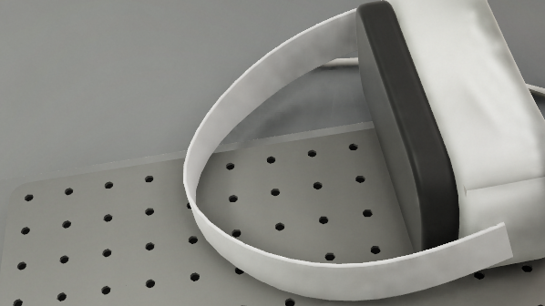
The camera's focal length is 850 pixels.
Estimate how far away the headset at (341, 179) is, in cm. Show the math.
Real size ≈ 18.5 cm
Endpoints: (206, 239), (532, 96)
Size in pixels = √((532 − 206)² + (239 − 96)²) = 356 px
Distance from the camera = focal length × real size ÷ size in pixels = 850 × 18.5 ÷ 356 = 44.2 cm
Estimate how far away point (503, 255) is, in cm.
42.6
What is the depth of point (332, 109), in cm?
55.6
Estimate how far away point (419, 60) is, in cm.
44.9
